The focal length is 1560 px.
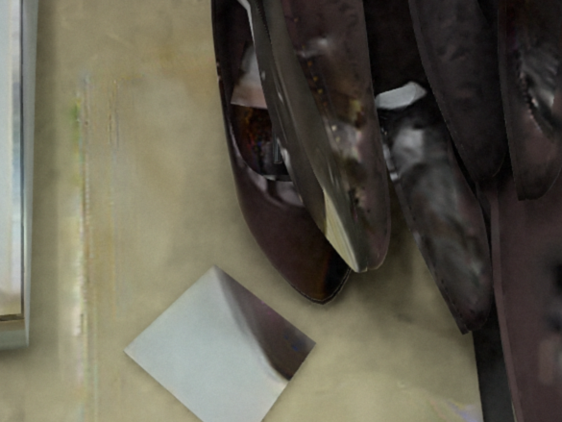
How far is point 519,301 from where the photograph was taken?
83.6 centimetres

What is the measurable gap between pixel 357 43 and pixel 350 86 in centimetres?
2.6

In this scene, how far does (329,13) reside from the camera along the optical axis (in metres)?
0.855

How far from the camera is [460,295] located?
838 mm

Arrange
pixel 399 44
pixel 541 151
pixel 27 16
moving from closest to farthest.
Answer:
pixel 541 151 < pixel 399 44 < pixel 27 16

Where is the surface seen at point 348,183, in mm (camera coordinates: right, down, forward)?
(36, -15, 832)

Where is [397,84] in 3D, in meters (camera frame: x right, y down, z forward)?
(0.065, -0.071, 0.879)

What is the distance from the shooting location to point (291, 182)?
0.911 metres

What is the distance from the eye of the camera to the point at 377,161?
84.2 cm

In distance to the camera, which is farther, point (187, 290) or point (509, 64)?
point (187, 290)

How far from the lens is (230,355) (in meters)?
0.906

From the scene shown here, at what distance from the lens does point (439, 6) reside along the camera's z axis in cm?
85.1

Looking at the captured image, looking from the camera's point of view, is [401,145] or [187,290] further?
[187,290]

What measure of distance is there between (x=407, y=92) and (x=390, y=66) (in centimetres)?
2.3

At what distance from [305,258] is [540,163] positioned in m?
0.154

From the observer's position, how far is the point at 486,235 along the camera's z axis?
86.9 cm

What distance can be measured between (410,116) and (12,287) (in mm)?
239

